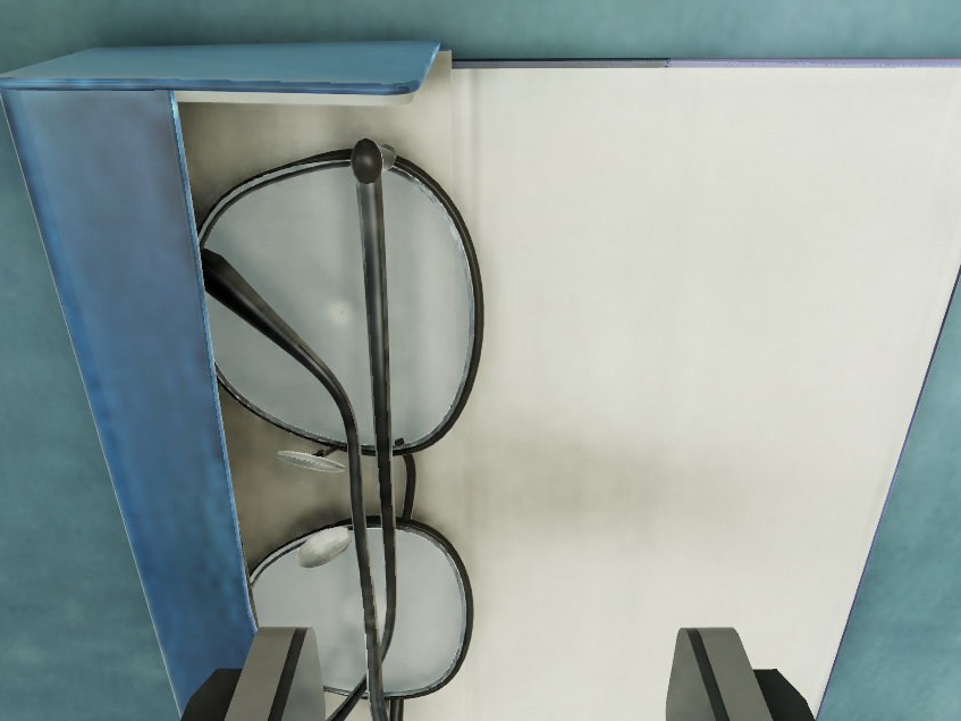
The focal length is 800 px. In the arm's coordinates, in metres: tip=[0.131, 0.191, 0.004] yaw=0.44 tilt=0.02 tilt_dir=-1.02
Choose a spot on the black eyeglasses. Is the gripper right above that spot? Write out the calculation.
Black eyeglasses: at (416, 606)
Spot straight below the gripper: (492, 467)
Error right in the image ~ -0.016 m
Error up in the image ~ -0.037 m
Image right, in the arm's axes = (cos(yaw), sin(yaw)) = (cos(0.44), sin(0.44)) = (0.905, 0.426)
Image up, in the arm's axes = (-sin(yaw), cos(yaw)) = (-0.426, 0.905)
Move = error right * image right + error up * image up = -0.016 * (0.905, 0.426) + (-0.037) * (-0.426, 0.905) = (0.001, -0.040) m
Goal = tip + move = (0.131, 0.191) + (0.001, -0.040) = (0.132, 0.151) m
Distance to move = sqrt(0.001**2 + (-0.040)**2) = 0.040 m
Lined up (within 0.02 m)? 0.040 >= 0.02, so no
